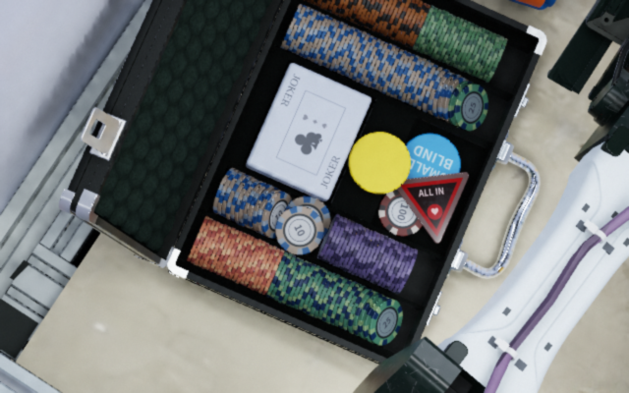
I need to know: is the yellow round button at pixel (386,162) over 80cm from the camera?
a) Yes
b) No
a) Yes
Need depth of pixel (363,76) from the camera.
a) 154cm
b) 217cm
a) 154cm
Depth of the white card deck at pixel (325,116) from the viewer?
a) 47cm
b) 85cm
c) 154cm
d) 277cm
c) 154cm
